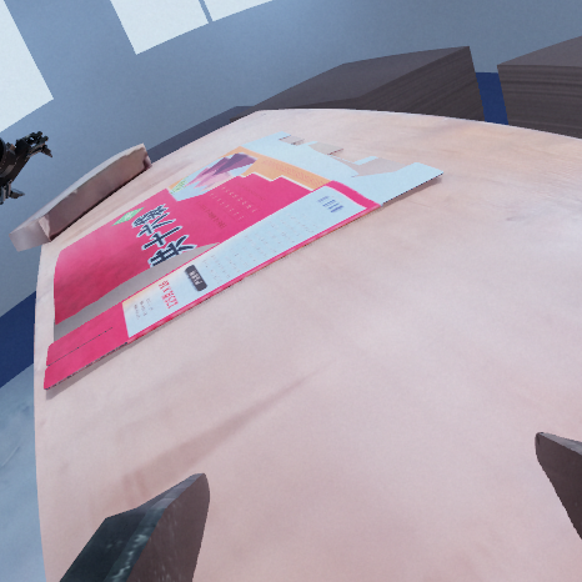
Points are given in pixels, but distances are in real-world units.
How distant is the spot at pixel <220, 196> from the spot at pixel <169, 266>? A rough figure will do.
6 inches
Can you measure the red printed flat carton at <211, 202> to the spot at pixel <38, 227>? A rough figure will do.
19 inches
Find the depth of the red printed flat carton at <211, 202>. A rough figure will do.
25 inches
